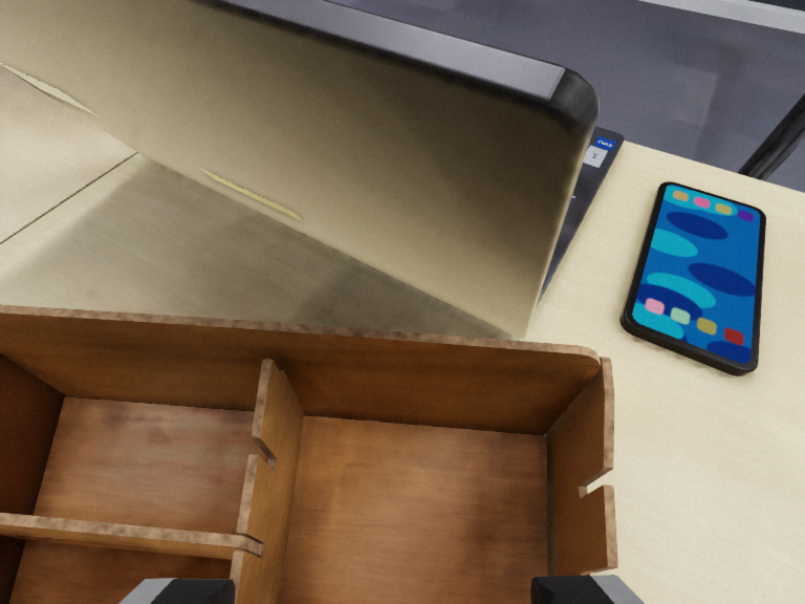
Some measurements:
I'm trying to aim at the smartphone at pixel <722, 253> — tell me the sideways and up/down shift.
Right by 24.1cm / up by 11.5cm
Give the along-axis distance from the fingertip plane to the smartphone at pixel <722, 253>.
22.2cm
